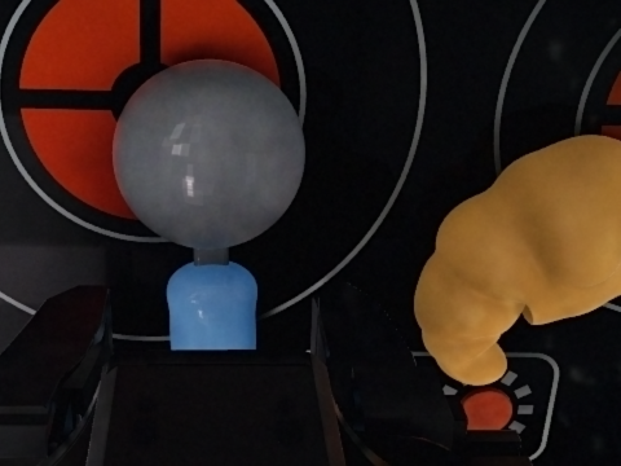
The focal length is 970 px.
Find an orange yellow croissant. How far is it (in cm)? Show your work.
Pixel: (514, 225)
Edges: (485, 190), (573, 317)
Size in pixels = sqrt((573 - 485)^2 + (317 - 190)^2) = 155 px
Physical size ≈ 2.9 cm
Distance from the camera = focal length * physical size / size in pixels = 970 * 2.9 / 155 = 18.1 cm
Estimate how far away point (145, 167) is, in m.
0.17
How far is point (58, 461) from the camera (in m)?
0.13
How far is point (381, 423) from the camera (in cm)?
14.4
